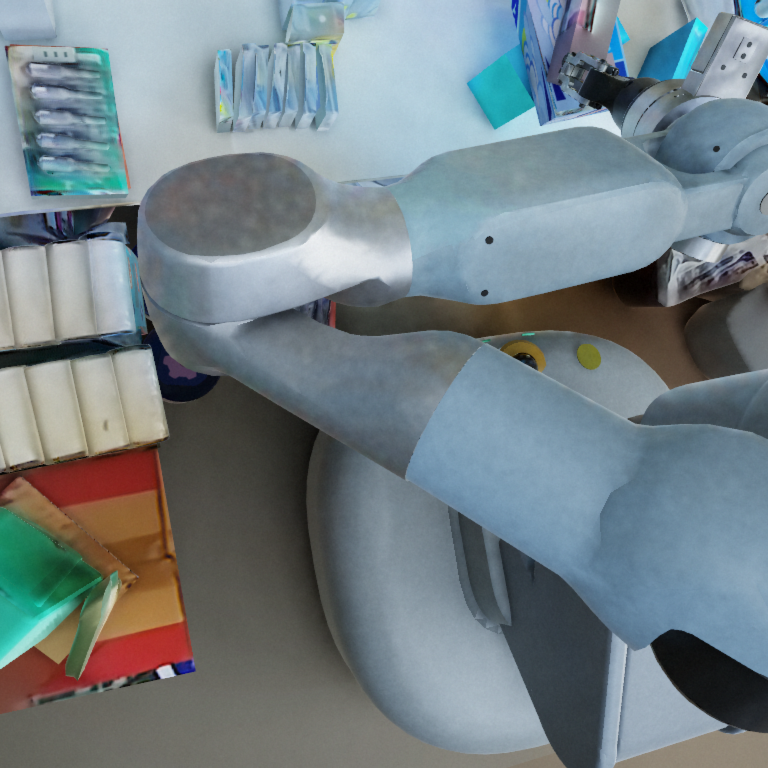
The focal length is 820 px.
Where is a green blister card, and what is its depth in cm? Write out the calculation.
Pixel: (54, 122)
Endpoints: (56, 46), (81, 198)
Span in the image = √((81 - 56)² + (198 - 46)²) = 154 px
Physical span ≈ 14.8 cm
Distance from the camera = focal length × physical span / span in the image = 820 × 14.8 / 154 = 78.8 cm
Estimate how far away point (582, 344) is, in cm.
112.6
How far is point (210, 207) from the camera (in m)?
0.444
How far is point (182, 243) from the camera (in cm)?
43.2
